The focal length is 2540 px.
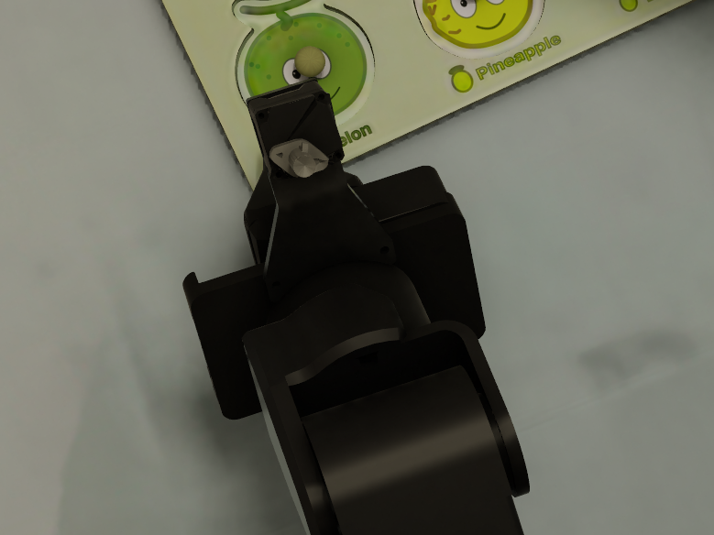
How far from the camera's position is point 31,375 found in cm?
98.4

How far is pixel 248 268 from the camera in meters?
0.893

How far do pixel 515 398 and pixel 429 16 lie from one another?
154 millimetres

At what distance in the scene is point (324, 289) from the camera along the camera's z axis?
2.905 ft

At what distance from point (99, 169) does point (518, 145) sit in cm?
16.5

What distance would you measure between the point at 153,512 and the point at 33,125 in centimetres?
15.8

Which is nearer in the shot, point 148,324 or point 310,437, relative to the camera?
point 310,437

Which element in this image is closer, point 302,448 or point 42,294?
point 302,448

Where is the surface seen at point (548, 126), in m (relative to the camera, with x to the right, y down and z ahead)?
(0.076, -0.056, 1.006)

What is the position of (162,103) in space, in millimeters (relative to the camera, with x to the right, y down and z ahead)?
(-76, -64, 999)

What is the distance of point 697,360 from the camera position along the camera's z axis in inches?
39.28

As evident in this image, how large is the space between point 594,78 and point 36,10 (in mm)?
222

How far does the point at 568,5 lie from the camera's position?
1.005 metres

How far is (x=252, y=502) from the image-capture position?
98.2cm

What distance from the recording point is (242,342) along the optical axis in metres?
0.907

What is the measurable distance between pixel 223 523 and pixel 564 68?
0.225 m

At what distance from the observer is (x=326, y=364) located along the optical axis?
85.6 centimetres

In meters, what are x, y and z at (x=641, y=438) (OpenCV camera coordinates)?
(0.111, 0.067, 0.993)

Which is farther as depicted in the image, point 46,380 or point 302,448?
point 46,380

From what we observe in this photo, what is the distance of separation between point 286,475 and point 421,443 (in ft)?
0.225

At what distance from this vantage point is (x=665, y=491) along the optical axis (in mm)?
991
